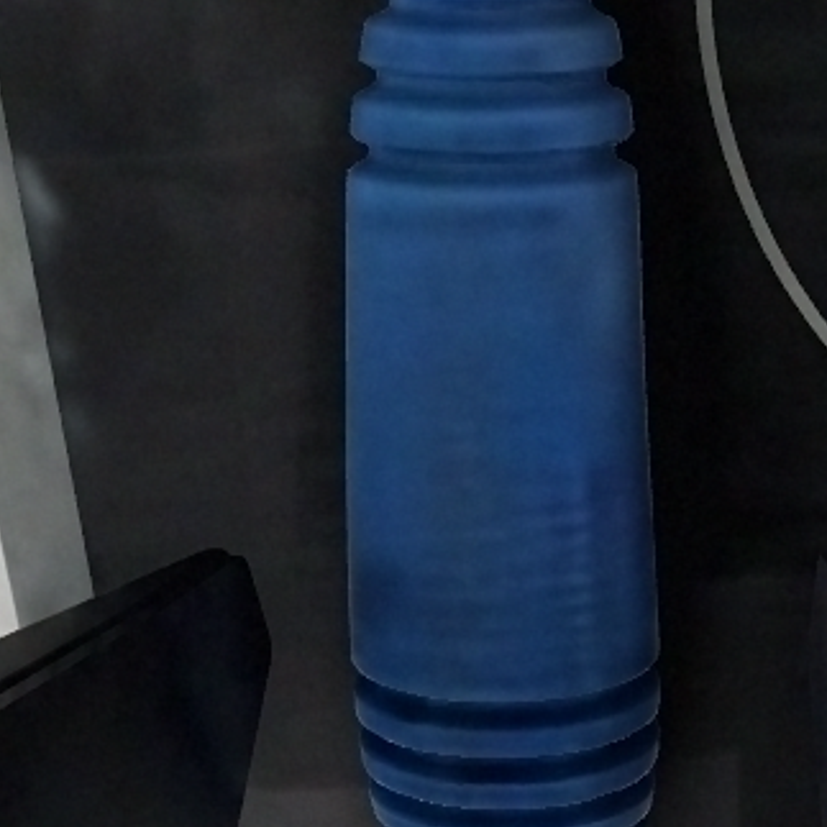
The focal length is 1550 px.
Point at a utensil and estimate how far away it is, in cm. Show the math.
Position in the image: (500, 262)
Edges: (345, 377), (644, 369)
Size in the image = sqrt((644 - 345)**2 + (377 - 369)**2) = 299 px
True size ~ 2.0 cm
Depth = focal length * true size / size in the image = 1550 * 2.0 / 299 = 10.4 cm
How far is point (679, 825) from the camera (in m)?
0.130
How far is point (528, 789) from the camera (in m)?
0.111
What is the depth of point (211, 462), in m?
0.121
